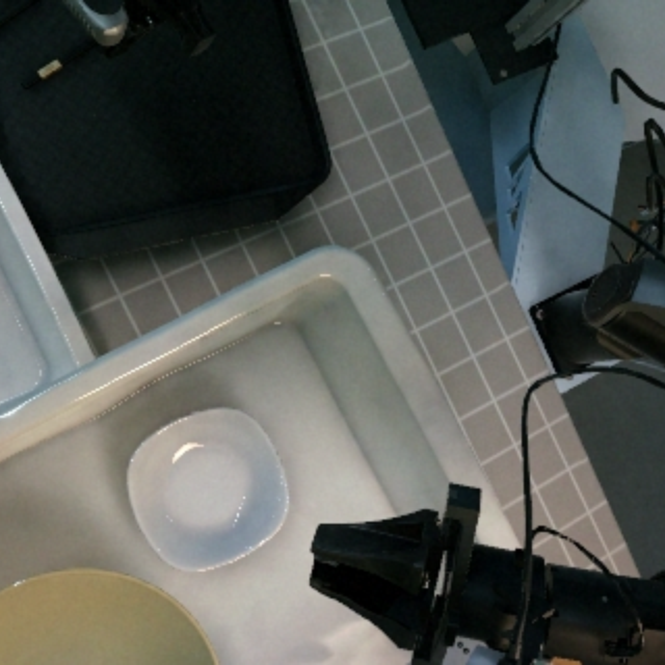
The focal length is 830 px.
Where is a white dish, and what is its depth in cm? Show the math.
Pixel: (231, 491)
Opposite edges: (137, 524), (278, 453)
Size in the image = √((278 - 137)² + (524 - 453)²) = 158 px
Real size ≈ 12.7 cm
Depth = focal length · real size / size in the image = 830 · 12.7 / 158 = 66.7 cm
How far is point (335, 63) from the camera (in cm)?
79.9
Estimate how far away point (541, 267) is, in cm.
84.8
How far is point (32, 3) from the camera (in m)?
0.715
